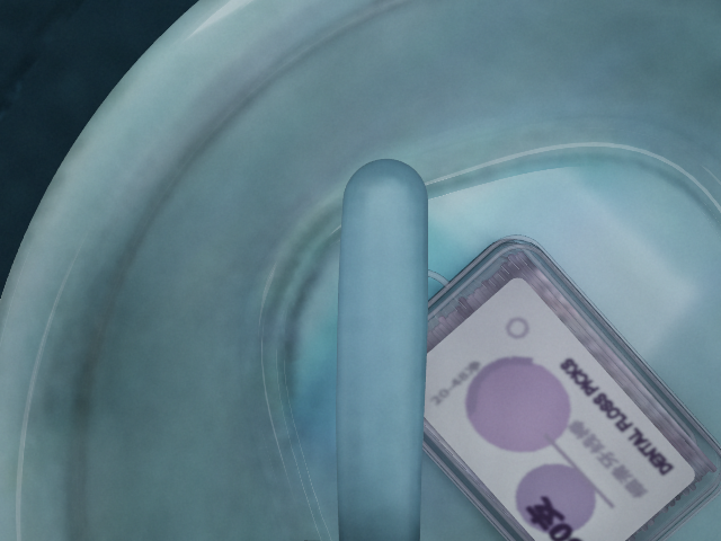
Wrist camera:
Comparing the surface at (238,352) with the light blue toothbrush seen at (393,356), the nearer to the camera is the light blue toothbrush seen at (393,356).
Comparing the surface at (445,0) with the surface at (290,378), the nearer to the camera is the surface at (445,0).
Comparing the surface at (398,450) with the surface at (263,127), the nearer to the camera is the surface at (398,450).
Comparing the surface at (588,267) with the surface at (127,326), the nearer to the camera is the surface at (127,326).
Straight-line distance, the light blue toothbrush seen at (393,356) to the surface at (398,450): 1.6 centimeters.
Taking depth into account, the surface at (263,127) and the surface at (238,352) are 8.3 centimeters apart.
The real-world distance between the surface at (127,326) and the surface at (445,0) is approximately 10.4 centimeters.
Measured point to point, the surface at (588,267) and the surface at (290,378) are 9.8 centimeters apart.
